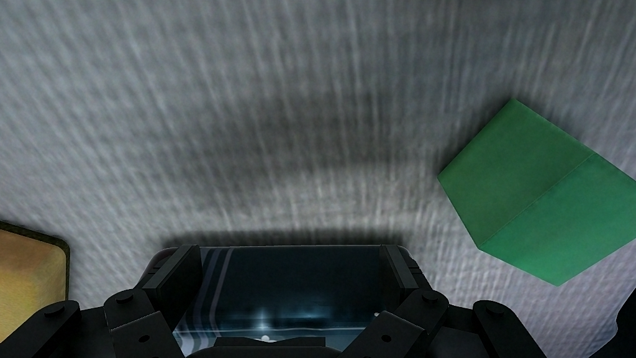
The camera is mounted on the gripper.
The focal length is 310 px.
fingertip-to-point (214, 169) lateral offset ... Left: 4.1cm
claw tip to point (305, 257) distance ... 2.4cm
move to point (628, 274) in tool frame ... Right: 22.6cm, then down: 4.0cm, then forward: 4.9cm
